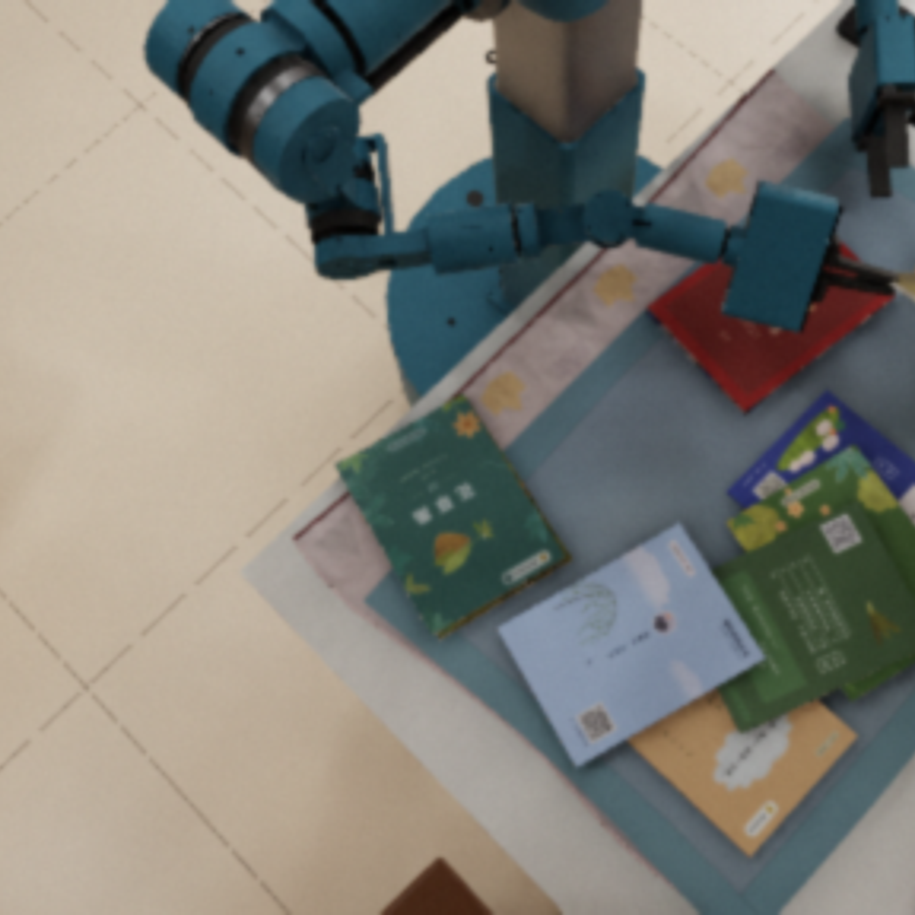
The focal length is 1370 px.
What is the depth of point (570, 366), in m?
1.587
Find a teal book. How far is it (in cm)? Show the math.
Pixel: (443, 557)
Endpoints: (401, 429), (499, 596)
Apparent size = √((499 − 401)² + (596 − 429)²) = 194 px
True size ≈ 22.7 cm
Distance = focal length × true size / apparent size = 1370 × 22.7 / 194 = 160.3 cm
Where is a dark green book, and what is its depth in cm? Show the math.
Pixel: (814, 573)
Endpoints: (769, 543), (837, 689)
Apparent size = √((837 − 769)² + (689 − 543)²) = 161 px
True size ≈ 16.7 cm
Distance = focal length × true size / apparent size = 1370 × 16.7 / 161 = 142.1 cm
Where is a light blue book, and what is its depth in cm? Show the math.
Pixel: (630, 662)
Endpoints: (537, 697), (722, 591)
Apparent size = √((722 − 537)² + (697 − 591)²) = 213 px
True size ≈ 22.7 cm
Distance = focal length × true size / apparent size = 1370 × 22.7 / 213 = 146.0 cm
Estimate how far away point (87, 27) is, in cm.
272.2
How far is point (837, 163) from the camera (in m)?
1.648
